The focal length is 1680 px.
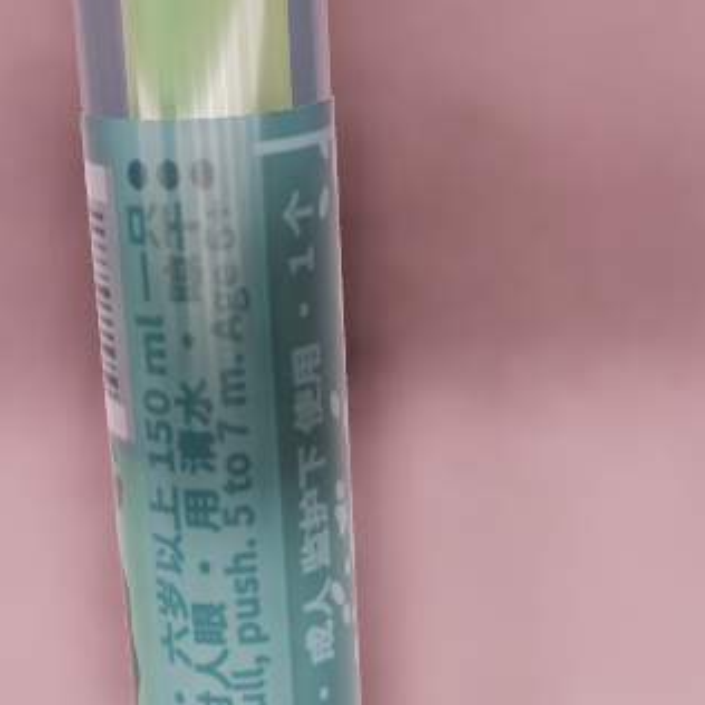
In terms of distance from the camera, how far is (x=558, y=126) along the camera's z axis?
20.0cm

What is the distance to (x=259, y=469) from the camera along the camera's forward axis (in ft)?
0.586

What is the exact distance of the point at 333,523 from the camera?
18.6 cm

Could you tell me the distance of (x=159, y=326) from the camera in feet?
0.573

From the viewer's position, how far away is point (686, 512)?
0.214 meters

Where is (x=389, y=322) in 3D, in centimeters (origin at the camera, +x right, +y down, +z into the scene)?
(0.4, -0.4, 20.6)

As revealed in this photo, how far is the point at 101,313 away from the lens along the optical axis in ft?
0.596

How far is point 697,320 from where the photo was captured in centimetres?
20.7

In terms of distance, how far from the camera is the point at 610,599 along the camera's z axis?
217mm

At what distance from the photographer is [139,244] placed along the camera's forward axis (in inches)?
6.81
